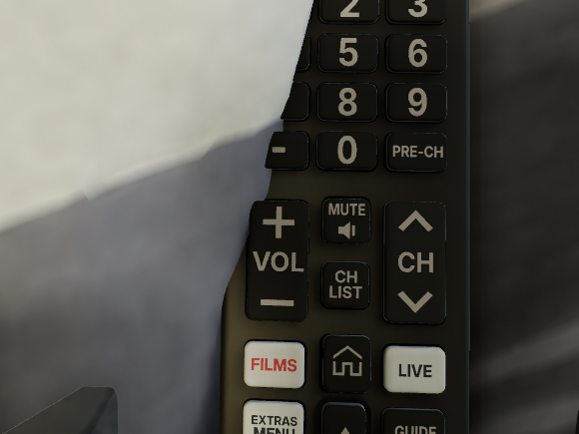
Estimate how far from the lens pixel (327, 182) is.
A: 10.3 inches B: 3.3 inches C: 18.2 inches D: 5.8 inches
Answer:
D
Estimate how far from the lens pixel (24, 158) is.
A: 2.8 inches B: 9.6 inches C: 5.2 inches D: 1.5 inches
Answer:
C
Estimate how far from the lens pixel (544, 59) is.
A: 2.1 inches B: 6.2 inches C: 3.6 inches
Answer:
B
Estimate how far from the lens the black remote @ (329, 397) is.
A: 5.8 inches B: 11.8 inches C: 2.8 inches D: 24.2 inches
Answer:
A
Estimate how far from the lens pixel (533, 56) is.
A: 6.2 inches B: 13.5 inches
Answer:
A
